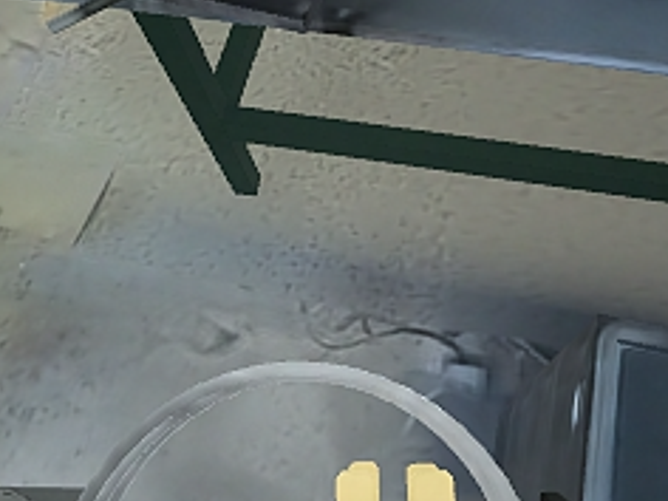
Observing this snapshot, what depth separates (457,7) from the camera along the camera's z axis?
11.91 inches

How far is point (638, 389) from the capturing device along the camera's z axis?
0.43 meters

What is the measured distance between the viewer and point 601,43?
283 mm

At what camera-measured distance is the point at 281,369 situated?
105mm

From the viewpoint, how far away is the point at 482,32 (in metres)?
0.29

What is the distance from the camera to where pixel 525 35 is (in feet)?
0.95

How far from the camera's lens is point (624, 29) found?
0.28 meters
